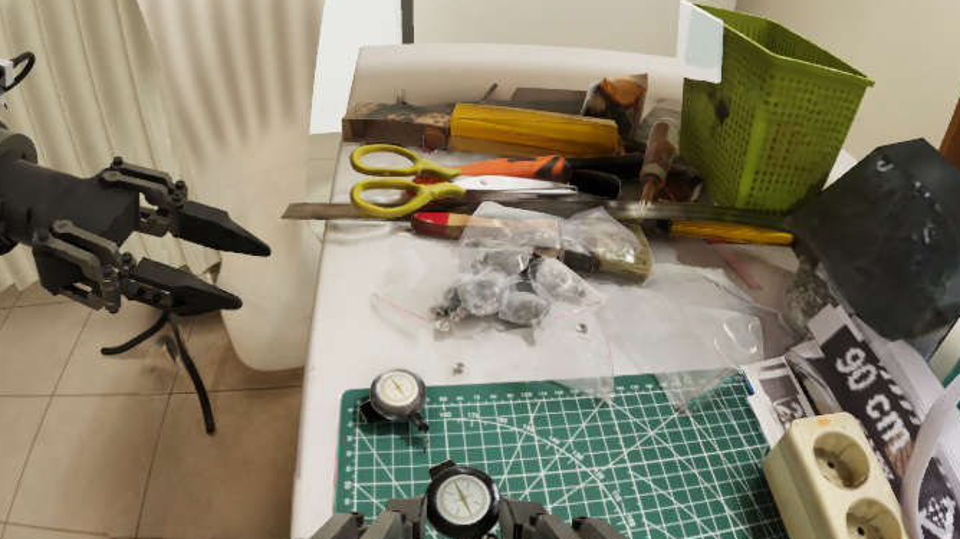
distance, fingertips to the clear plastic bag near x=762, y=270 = 32.8 cm.
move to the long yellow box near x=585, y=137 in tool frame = 12.8 cm right; 27.4 cm up; 27.4 cm forward.
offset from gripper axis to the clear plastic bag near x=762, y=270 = 25.1 cm right; 12.8 cm up.
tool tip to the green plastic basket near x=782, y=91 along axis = 12.7 cm.
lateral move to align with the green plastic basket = 26.7 cm right.
